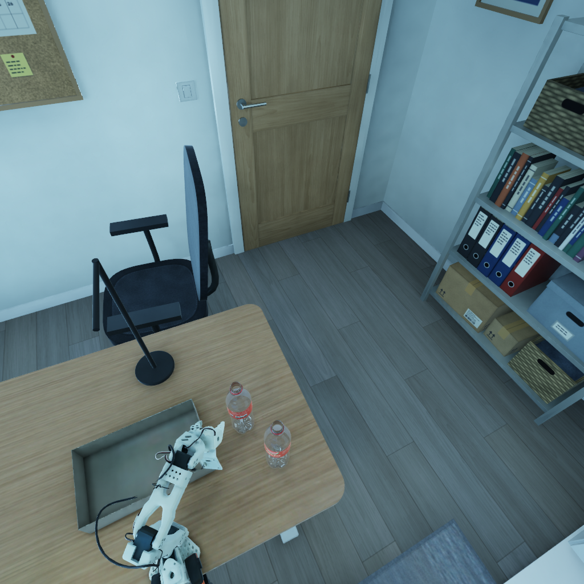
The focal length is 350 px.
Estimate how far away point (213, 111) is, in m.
1.796
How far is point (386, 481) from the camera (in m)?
1.579
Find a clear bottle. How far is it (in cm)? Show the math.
Location: (242, 421)
Endpoints: (227, 410), (252, 404)
Size in pixels = √((252 − 227)² + (410 − 404)²) = 26 px
Actual size ≈ 6.2 cm
Depth = focal length × actual size ÷ size in pixels = 350 × 6.2 ÷ 26 = 83.5 cm
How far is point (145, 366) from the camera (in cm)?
109.3
